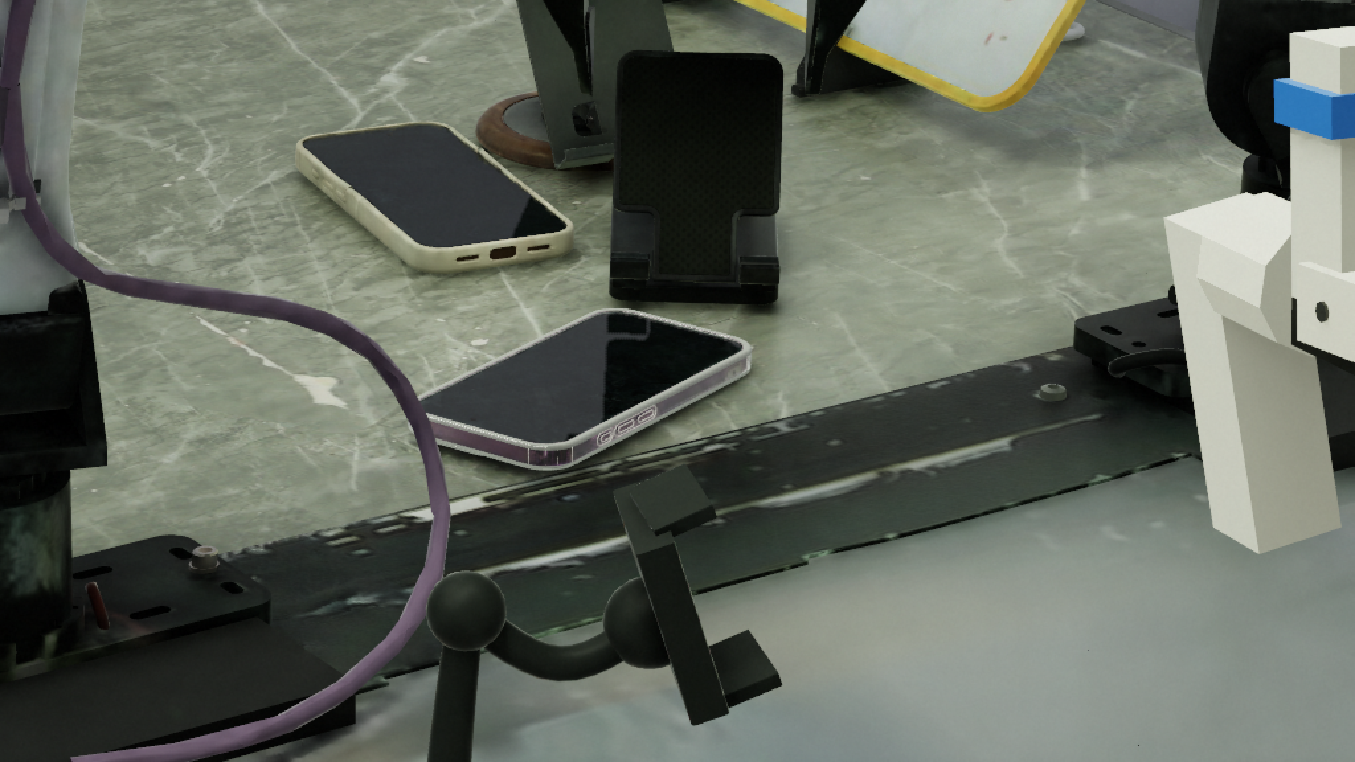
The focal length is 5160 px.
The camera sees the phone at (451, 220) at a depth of 221 centimetres.
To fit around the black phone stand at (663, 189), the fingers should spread 7 centimetres.
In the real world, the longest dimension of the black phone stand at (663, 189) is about 10 centimetres.
